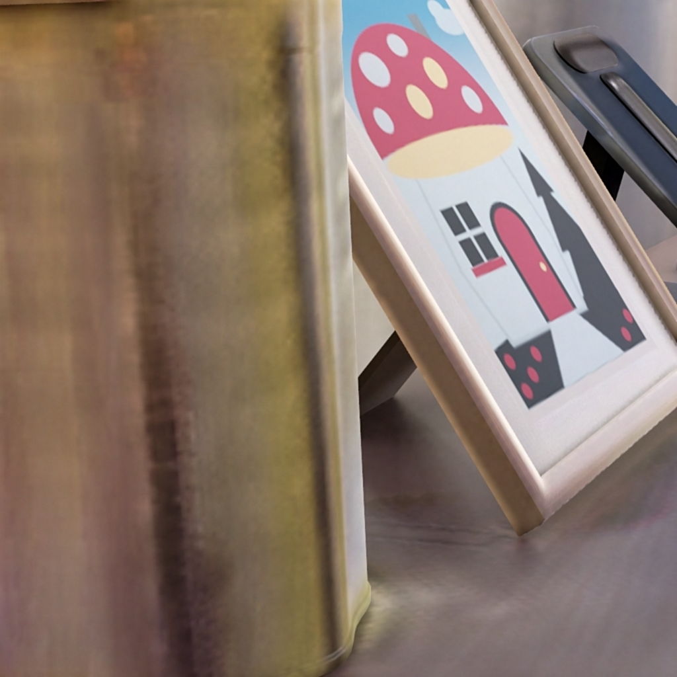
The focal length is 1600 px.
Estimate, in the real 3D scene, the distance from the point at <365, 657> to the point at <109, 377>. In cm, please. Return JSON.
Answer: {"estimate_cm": 9.5}
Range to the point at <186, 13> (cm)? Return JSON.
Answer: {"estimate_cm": 31.0}
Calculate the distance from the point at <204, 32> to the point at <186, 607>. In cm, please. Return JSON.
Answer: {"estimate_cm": 11.9}
